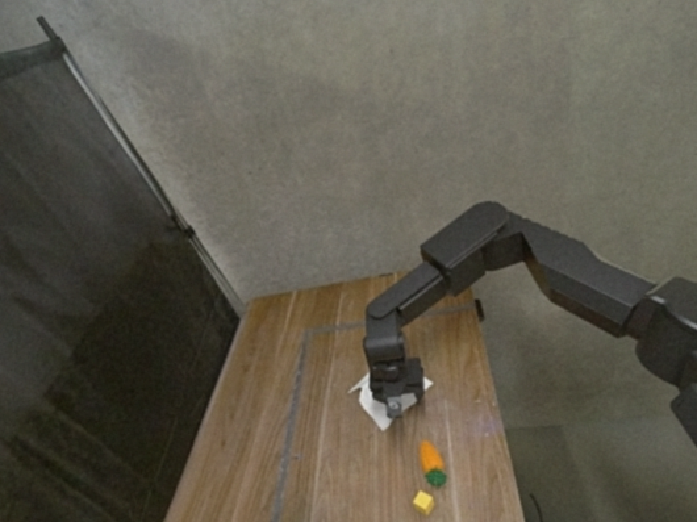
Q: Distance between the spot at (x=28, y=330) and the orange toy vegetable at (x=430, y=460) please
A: 2.5 feet.
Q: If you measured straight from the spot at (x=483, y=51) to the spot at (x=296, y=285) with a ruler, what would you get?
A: 2.8 feet.
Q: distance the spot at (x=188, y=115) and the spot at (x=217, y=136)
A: 0.3 feet.
